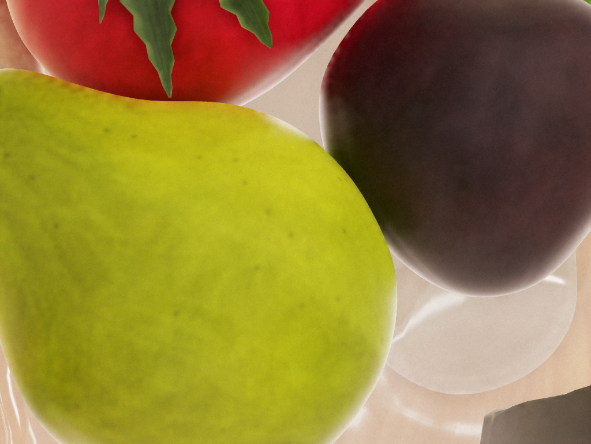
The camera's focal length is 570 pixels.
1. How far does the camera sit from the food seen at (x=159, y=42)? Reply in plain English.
74 mm.
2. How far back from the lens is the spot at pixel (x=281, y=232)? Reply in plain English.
Roughly 81 mm from the viewpoint.
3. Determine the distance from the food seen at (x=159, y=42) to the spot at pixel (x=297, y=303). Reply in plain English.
Best guess: 39 mm.
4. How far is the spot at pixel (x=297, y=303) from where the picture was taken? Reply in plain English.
About 79 mm from the camera.
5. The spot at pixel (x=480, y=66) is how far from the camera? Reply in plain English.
Close to 86 mm.
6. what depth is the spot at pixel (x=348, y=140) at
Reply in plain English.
102 mm or so.
